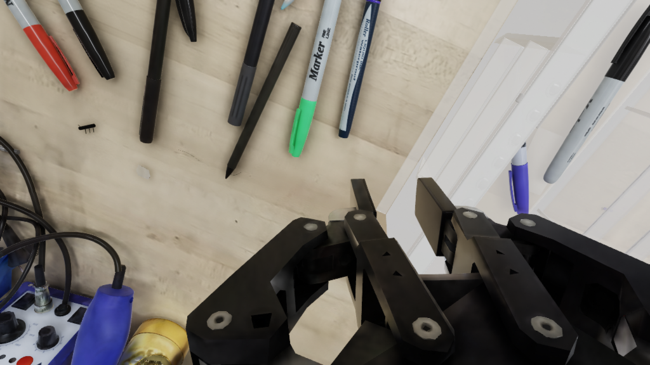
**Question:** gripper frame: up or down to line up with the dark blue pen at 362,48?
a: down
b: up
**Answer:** b

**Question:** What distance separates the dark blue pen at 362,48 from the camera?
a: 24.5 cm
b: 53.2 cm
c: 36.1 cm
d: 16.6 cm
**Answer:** a

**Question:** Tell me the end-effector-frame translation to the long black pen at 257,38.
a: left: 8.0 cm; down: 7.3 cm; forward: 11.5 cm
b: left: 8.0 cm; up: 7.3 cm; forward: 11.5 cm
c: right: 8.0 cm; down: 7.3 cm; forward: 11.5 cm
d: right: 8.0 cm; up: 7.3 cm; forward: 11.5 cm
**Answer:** b

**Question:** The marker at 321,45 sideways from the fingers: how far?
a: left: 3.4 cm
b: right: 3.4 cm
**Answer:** a

